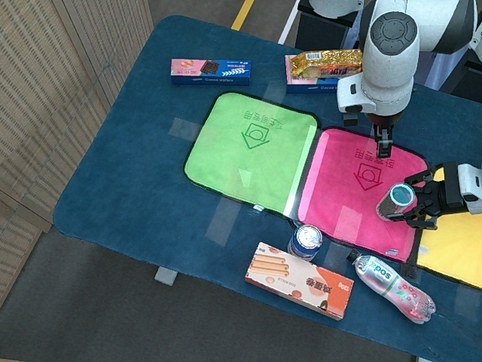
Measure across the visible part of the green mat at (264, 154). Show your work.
True size ≈ 31.3 cm
Opposite edges: (189, 181), (305, 140)
Apparent size = √((305 - 189)² + (181 - 140)²) = 123 px
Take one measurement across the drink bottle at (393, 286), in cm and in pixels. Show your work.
True size ≈ 5.5 cm
Opposite edges: (386, 297), (401, 277)
Apparent size = √((401 - 386)² + (297 - 277)²) = 25 px
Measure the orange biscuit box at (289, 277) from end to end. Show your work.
True size ≈ 22.0 cm
Opposite edges: (251, 261), (347, 301)
Apparent size = √((347 - 251)² + (301 - 261)²) = 104 px
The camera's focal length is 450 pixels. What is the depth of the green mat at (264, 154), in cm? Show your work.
Depth = focal length · true size / apparent size = 450 · 31.3 / 123 = 114.5 cm
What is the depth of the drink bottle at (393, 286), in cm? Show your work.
Depth = focal length · true size / apparent size = 450 · 5.5 / 25 = 99.0 cm
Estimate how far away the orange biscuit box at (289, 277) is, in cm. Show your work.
Depth = focal length · true size / apparent size = 450 · 22.0 / 104 = 95.2 cm
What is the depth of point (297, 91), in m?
1.21
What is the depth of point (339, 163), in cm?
113.6
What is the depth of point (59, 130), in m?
1.56
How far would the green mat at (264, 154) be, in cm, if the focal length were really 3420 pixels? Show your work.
Depth = focal length · true size / apparent size = 3420 · 31.3 / 123 = 870.3 cm
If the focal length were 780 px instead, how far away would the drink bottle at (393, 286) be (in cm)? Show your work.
Depth = focal length · true size / apparent size = 780 · 5.5 / 25 = 171.6 cm
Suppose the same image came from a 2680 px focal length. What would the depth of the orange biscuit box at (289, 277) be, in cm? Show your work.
Depth = focal length · true size / apparent size = 2680 · 22.0 / 104 = 566.9 cm
